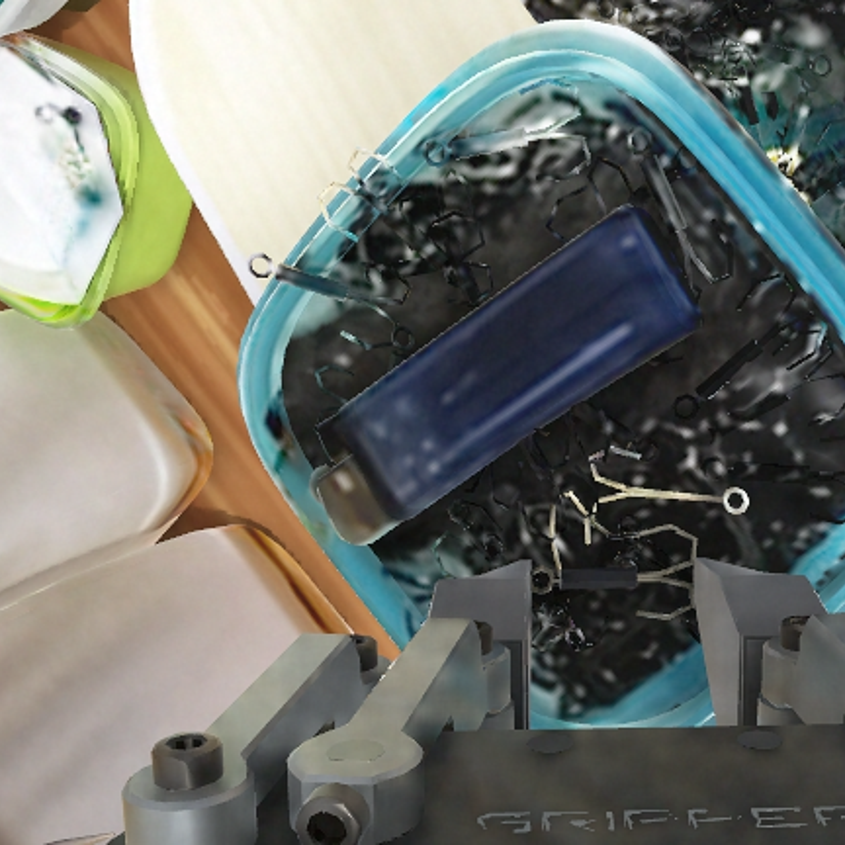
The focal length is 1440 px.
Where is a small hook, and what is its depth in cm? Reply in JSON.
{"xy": [621, 576], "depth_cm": 22.5}
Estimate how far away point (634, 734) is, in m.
0.139
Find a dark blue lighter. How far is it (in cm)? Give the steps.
Position in the image: (398, 425)
Endpoints: (458, 321), (532, 433)
Span in the image = sqrt((532 - 458)^2 + (433 - 321)^2) = 134 px
Physical span: about 2.3 cm
Depth = focal length * physical span / span in the image = 1440 * 2.3 / 134 = 24.7 cm
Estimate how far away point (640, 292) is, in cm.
22.4
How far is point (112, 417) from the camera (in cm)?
64.2
